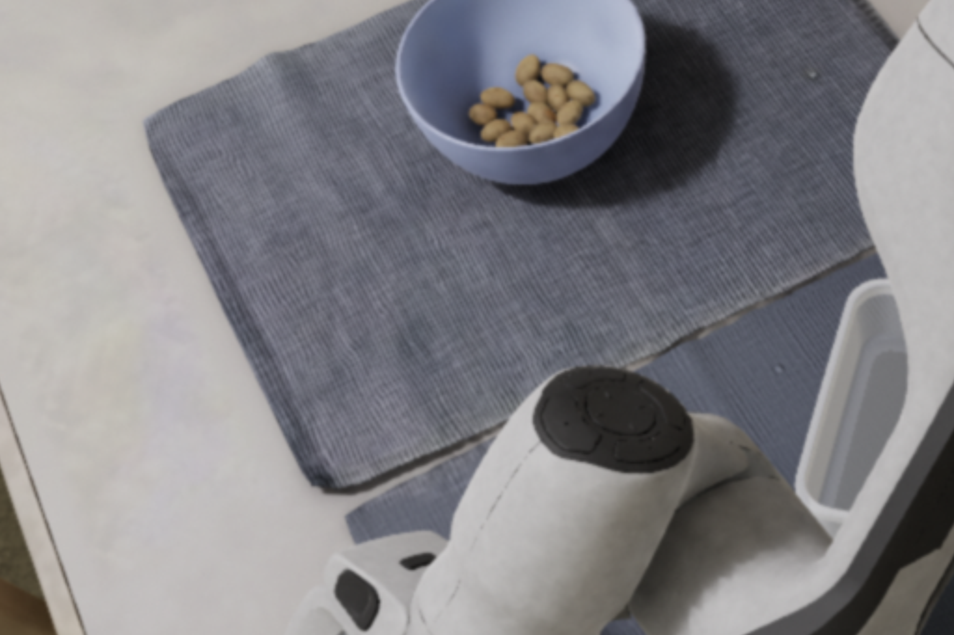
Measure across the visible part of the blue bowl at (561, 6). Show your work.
True size ≈ 15.2 cm
Edges: (396, 72), (644, 72)
Apparent size = 644 − 396 = 248 px
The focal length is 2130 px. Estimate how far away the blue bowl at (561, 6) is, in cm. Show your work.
Depth = focal length × true size ÷ apparent size = 2130 × 15.2 ÷ 248 = 130.5 cm
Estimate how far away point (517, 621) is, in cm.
93.2
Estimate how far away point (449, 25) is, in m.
1.32
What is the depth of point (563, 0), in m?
1.33
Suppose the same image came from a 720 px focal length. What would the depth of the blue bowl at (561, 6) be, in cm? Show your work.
Depth = focal length × true size ÷ apparent size = 720 × 15.2 ÷ 248 = 44.1 cm
